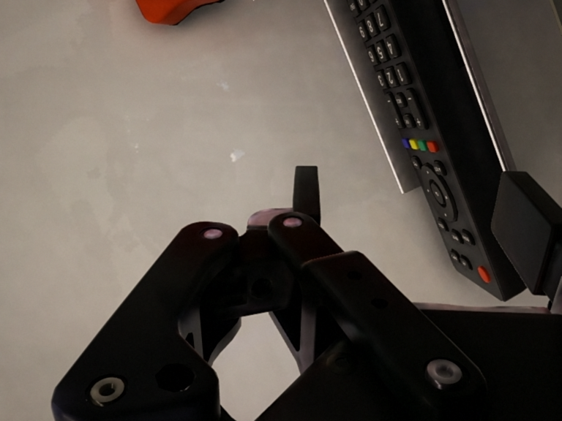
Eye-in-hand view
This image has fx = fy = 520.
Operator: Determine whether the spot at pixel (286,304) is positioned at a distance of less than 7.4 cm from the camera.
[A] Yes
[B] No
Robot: B
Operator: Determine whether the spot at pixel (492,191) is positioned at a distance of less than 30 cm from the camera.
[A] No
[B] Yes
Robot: B
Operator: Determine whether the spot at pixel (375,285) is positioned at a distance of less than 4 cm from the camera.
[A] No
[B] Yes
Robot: A
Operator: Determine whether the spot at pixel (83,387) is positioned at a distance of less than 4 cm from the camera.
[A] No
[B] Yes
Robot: A
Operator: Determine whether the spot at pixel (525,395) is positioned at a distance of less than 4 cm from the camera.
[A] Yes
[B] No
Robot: B
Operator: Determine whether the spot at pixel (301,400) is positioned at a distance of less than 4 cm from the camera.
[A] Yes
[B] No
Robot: B
